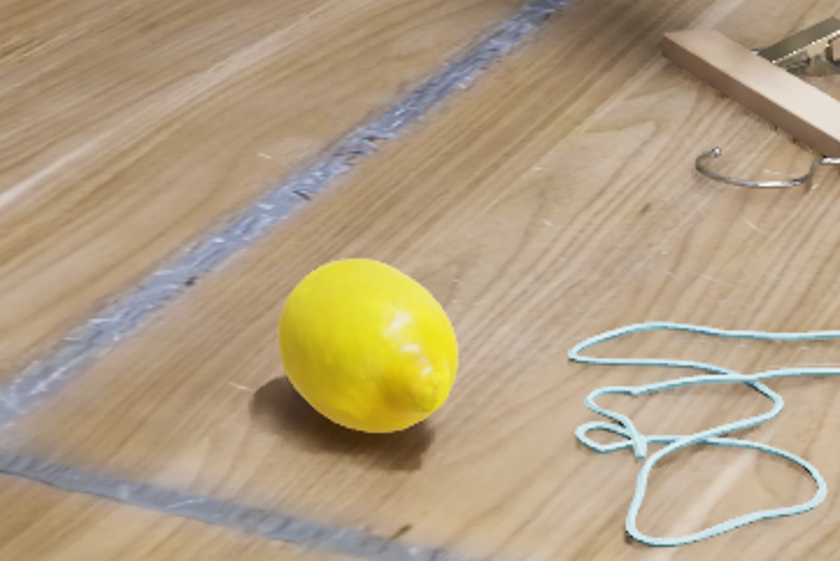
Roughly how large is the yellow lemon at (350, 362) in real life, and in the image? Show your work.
True size ≈ 5.7 cm
Opposite edges: (309, 404), (425, 288)
Apparent size = √((425 - 309)² + (404 - 288)²) = 164 px
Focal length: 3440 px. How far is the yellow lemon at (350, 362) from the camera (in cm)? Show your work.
Distance = focal length × true size / apparent size = 3440 × 5.7 / 164 = 119.6 cm
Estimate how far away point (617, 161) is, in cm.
151.4
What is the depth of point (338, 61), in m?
1.613
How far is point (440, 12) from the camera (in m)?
1.705
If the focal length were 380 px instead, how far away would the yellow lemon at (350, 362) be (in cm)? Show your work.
Distance = focal length × true size / apparent size = 380 × 5.7 / 164 = 13.2 cm
